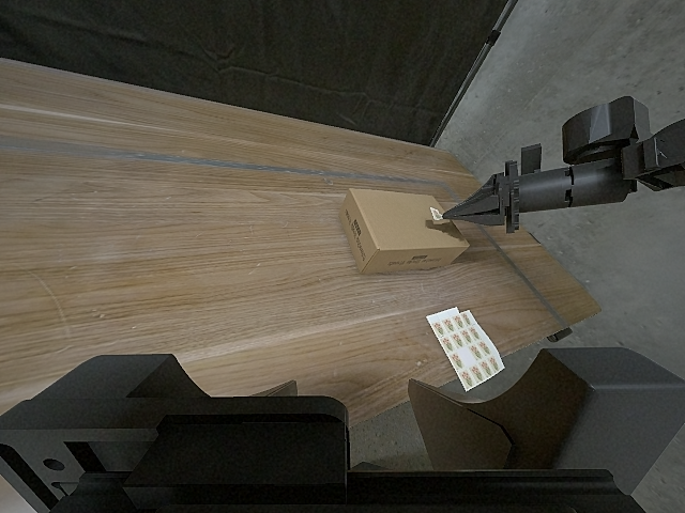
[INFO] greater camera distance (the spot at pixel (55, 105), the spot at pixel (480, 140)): The spot at pixel (480, 140)
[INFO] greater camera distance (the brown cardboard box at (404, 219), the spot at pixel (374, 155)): The spot at pixel (374, 155)
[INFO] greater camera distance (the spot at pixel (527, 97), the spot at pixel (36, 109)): The spot at pixel (527, 97)
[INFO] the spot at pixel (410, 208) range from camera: 0.42 metres
